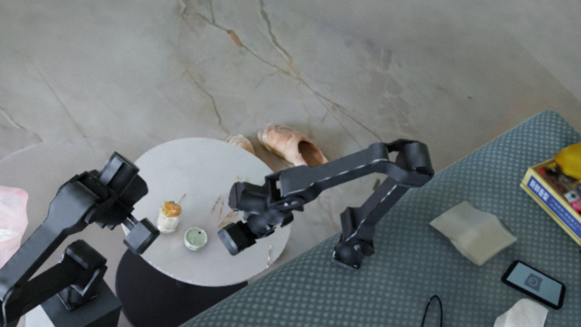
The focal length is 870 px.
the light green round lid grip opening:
0.05m.
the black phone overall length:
0.15m.
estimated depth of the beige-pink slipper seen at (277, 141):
2.67m.
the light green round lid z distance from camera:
1.94m.
